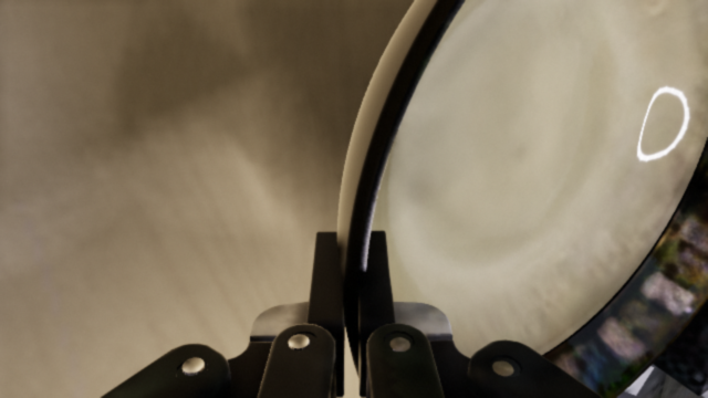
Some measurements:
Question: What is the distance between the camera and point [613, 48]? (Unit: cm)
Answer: Somewhere near 21 centimetres.

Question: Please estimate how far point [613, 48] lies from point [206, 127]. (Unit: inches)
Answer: Around 6 inches.

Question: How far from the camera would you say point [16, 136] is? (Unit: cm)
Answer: I'd say 17 centimetres.

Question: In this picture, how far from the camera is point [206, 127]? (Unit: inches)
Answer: It's 8 inches away.

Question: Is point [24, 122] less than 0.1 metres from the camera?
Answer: no

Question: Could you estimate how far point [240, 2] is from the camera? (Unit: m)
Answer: I'd estimate 0.19 metres.

